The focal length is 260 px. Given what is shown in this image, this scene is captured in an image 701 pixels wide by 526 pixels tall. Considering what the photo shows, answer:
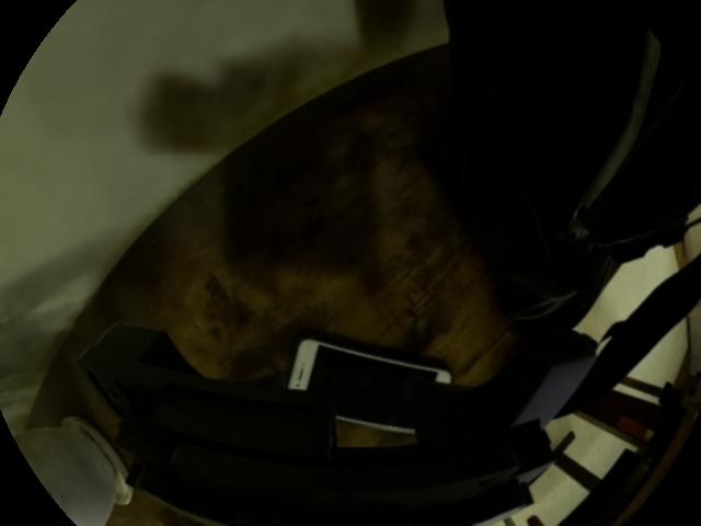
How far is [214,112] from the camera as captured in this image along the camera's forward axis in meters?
0.186

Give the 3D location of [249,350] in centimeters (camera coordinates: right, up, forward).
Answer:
(-8.8, -7.6, 20.8)

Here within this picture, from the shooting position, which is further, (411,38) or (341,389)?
(411,38)

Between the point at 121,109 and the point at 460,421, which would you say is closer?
the point at 460,421

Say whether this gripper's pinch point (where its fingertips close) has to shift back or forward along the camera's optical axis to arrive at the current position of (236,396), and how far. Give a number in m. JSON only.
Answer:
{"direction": "back", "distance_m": 0.115}

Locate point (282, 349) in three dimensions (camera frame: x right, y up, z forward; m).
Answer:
(-0.058, -0.073, 0.209)

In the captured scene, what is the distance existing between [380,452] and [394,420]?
0.201 m

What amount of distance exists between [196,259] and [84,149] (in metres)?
0.142

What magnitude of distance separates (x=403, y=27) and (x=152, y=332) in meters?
0.353

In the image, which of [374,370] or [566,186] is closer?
[566,186]

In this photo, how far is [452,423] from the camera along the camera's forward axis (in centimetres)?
7.9

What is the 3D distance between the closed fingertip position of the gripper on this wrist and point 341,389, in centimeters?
6.0

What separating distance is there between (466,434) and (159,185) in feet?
1.000

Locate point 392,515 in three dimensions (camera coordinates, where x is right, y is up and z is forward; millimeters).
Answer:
(6, -36, 24)

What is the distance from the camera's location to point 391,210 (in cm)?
22.1

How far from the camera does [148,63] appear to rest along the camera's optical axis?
0.099m

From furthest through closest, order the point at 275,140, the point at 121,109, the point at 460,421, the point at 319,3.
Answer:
1. the point at 275,140
2. the point at 319,3
3. the point at 121,109
4. the point at 460,421

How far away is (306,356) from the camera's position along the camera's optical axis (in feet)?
0.659

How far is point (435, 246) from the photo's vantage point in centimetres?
22.0

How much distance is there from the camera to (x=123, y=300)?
0.205 meters

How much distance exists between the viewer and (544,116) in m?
0.066

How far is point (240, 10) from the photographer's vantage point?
0.357 ft

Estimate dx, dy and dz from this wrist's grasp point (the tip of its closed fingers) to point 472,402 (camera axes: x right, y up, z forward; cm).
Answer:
(4.2, 2.8, -8.1)

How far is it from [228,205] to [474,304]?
24.1 centimetres

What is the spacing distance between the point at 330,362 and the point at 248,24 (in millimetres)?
273

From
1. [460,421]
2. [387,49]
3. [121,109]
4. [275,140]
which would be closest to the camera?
[460,421]

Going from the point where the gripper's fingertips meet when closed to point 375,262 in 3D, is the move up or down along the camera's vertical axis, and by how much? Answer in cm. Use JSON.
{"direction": "up", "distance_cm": 7.2}
